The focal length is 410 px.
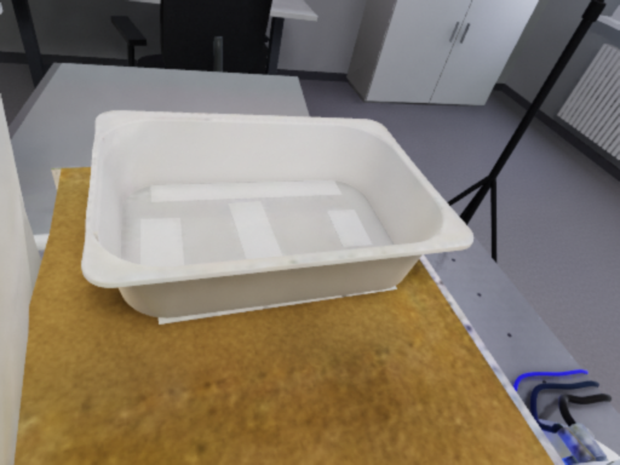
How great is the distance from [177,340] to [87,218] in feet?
0.488

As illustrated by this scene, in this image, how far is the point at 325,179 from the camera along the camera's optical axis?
2.226ft

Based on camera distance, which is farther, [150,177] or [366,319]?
[150,177]

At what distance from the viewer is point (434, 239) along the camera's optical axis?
463 mm

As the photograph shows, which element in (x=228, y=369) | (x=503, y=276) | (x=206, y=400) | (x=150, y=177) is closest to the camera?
(x=206, y=400)

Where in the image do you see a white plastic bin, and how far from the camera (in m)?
(173,222), 0.542 m

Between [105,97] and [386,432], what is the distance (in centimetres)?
110.8

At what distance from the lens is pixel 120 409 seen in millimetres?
367

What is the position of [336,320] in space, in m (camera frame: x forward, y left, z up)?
(0.483, -0.030, -0.103)

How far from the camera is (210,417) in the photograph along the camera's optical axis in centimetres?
37.7

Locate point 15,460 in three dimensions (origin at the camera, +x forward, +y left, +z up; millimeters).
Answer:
(325, 232, -180)

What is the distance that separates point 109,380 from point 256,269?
0.560 feet

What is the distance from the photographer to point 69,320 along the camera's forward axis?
16.47 inches

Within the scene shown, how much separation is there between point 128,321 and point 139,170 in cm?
22.5

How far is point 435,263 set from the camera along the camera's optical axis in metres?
0.893

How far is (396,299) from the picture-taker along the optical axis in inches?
20.68

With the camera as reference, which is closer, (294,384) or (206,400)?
(206,400)

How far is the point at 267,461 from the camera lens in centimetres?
36.0
